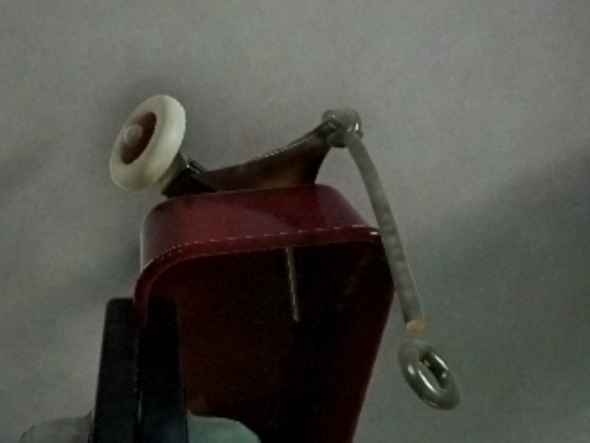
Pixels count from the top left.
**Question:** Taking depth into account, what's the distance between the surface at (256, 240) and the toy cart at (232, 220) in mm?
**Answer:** 9 millimeters

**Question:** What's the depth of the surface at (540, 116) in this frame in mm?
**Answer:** 192 millimeters

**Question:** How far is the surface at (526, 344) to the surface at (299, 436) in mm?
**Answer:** 94 millimeters

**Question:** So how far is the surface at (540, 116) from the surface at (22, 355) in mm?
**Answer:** 154 millimeters

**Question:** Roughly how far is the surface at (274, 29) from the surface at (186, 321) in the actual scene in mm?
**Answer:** 67 millimeters

